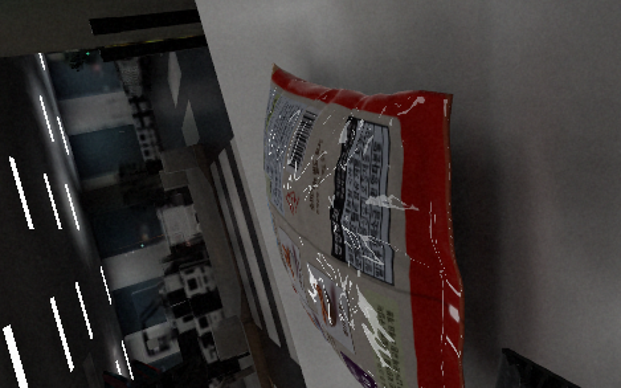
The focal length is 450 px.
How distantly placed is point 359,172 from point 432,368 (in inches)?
3.04

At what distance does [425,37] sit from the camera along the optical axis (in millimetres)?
178

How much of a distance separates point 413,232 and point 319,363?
1.256 ft

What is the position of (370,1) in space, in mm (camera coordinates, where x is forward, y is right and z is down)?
(209, 29, -92)

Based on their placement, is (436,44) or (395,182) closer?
(395,182)

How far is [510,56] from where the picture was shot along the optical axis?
141mm

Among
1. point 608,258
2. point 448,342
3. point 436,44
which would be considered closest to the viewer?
point 608,258

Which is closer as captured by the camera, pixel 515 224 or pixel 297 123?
pixel 515 224

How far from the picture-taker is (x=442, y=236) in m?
0.133

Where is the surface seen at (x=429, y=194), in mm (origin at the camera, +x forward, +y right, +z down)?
(134, 37, 0)

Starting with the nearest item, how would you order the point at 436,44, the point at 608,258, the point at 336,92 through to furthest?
the point at 608,258
the point at 436,44
the point at 336,92

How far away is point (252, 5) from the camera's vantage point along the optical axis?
37.4 centimetres

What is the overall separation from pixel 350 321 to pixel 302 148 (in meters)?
0.077

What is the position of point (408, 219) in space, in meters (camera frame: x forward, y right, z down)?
(0.145, 0.033, 0.008)

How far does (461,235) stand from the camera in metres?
0.192

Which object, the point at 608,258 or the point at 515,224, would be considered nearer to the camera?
the point at 608,258

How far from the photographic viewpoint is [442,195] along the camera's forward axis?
0.127m

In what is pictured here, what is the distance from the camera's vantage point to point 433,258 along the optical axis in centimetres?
14.3

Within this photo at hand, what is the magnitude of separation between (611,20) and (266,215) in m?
0.447

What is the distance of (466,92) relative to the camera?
16.4cm

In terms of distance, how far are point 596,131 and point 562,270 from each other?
0.167 feet

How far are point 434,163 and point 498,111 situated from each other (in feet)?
0.144

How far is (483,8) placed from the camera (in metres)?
0.146
